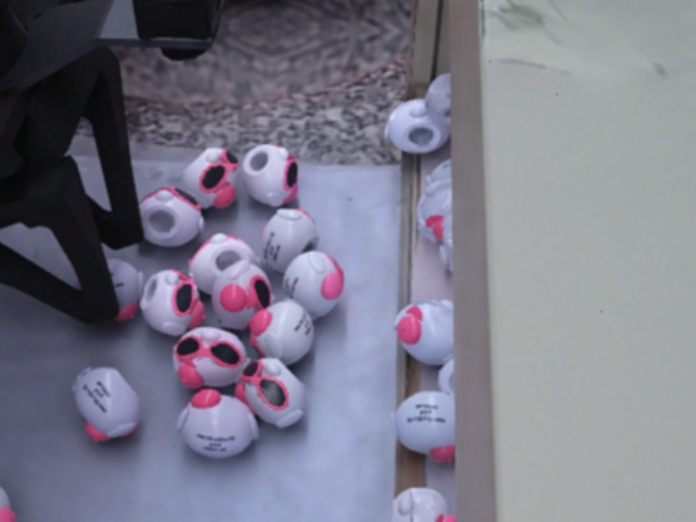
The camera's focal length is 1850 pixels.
(1) Is the spot at pixel (649,348) less than 22cm away from where the picture was taken? Return JSON.
Solution: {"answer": false}
(2) distance from the spot at pixel (43,394) to the spot at pixel (649,348) in centimetres? Round it. Return JSON.
Solution: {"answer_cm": 41}
(3) Straight-line distance, the spot at pixel (533,329) to the spot at pixel (330,507) in centimetres? Round it. Return JSON.
Solution: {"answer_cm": 35}
(4) Which of the spot at pixel (211,116) and the spot at pixel (43,394) is the camera farther from? Return JSON.
Solution: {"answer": "spot at pixel (211,116)"}
(5) Depth of the spot at pixel (110,265) from the viewer in centimetres? Round it. Return JSON.
Solution: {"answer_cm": 70}
